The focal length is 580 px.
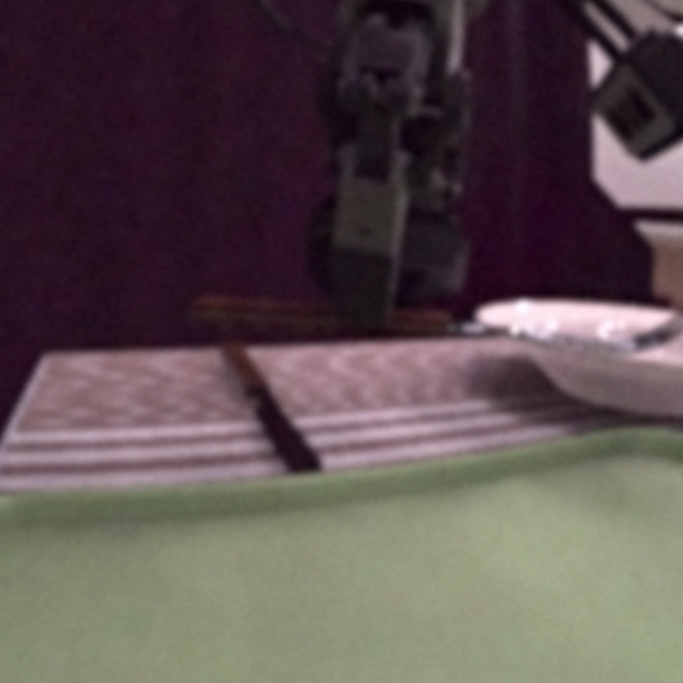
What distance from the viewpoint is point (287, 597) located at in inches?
4.86

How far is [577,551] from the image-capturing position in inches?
5.74

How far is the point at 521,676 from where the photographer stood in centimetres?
9.9

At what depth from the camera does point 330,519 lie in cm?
16.2

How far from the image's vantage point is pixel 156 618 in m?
0.110

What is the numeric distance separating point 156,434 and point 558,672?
179 mm

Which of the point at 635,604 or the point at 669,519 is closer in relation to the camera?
the point at 635,604

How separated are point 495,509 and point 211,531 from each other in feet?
0.277

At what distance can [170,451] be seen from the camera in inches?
8.38

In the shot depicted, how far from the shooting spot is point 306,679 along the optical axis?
0.319 ft

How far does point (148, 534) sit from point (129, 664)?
0.052 meters

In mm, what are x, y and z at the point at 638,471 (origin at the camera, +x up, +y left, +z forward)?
(-48, -113, 199)

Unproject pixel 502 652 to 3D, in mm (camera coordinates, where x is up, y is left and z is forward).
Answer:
(-63, -35, 106)

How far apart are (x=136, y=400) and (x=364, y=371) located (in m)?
0.141

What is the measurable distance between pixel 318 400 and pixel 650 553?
0.181 metres

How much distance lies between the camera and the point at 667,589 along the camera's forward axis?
124 mm

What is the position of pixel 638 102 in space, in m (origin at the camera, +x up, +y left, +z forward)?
(0.101, -0.134, 0.221)

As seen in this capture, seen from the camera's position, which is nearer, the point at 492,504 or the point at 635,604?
the point at 635,604

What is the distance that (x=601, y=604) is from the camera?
0.121 metres

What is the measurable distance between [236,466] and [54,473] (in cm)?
6.5
